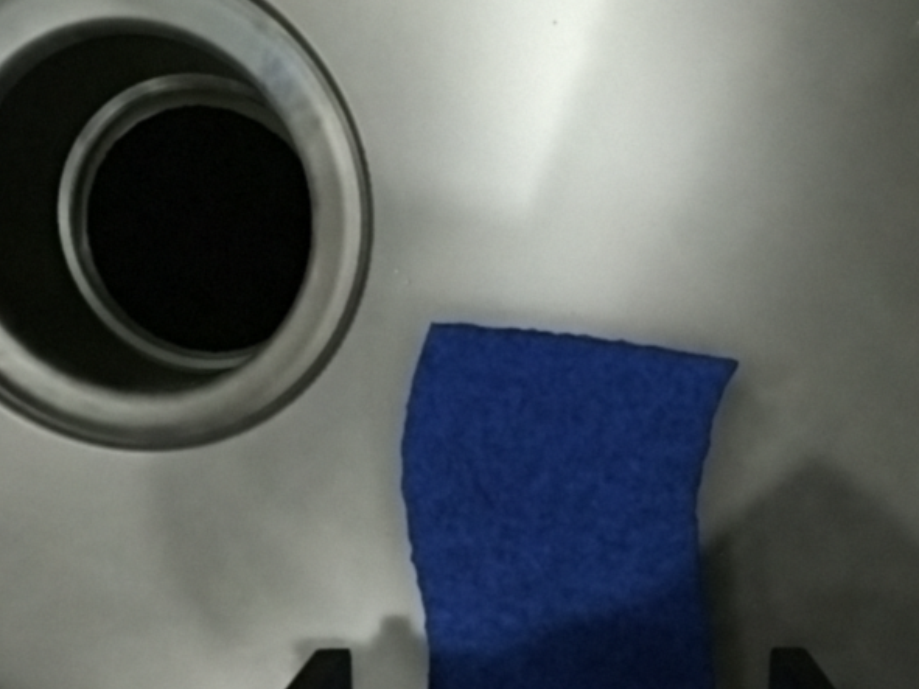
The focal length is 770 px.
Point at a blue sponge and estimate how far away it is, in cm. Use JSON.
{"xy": [517, 568], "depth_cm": 17.5}
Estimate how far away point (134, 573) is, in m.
0.199
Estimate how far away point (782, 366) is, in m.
0.189
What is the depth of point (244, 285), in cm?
23.7
